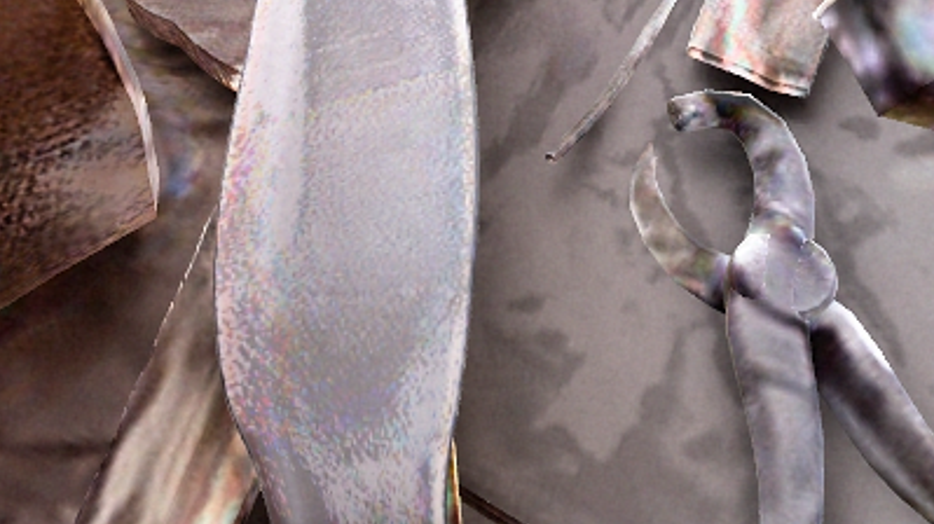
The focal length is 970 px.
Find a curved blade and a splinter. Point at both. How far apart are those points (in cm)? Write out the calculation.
Curved blade: pixel (333, 150), depth ≈ 19.3 cm
Splinter: pixel (670, 1), depth ≈ 24.3 cm
Difference in the image plane ≈ 9.2 cm
Depth difference = 24.3 - 19.3 = 5.0 cm
Total distance = √(difference in the image plane² + depth difference²) = √(9.2² + 5.0²) = 10.5 cm
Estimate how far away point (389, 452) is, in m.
0.163
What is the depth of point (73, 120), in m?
0.152
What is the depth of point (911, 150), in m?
0.226
